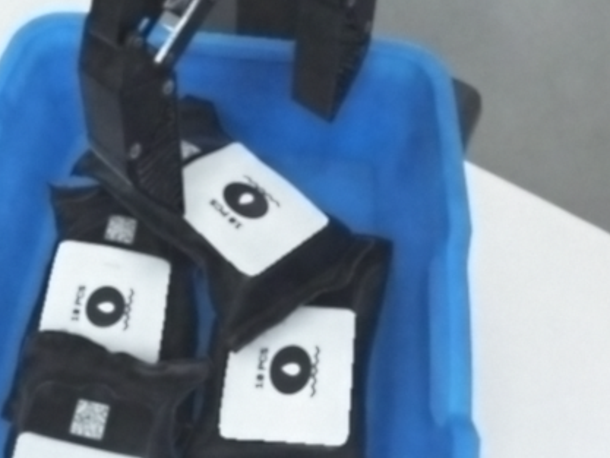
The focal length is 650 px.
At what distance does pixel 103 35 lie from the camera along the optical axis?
0.615 feet

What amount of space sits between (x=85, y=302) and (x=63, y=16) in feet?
0.514

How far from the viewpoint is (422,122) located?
1.067 feet

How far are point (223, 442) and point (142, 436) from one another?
37 millimetres

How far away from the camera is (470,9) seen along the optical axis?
168.2 cm

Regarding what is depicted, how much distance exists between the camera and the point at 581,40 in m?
1.672

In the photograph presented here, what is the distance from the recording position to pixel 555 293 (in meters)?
0.354

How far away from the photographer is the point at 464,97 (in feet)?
3.705

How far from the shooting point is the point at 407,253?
1.023 ft

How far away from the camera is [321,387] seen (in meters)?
0.272

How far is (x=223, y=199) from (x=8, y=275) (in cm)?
12.0

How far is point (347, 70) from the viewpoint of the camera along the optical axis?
0.297 meters

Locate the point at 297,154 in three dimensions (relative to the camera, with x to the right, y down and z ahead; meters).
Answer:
(-0.004, -0.044, 0.380)

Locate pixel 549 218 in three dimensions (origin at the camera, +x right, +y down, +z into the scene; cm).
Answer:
(15.1, -0.4, 38.0)

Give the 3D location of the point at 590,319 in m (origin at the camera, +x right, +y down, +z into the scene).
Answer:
(0.164, 0.055, 0.346)

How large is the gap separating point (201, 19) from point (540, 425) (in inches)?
10.15
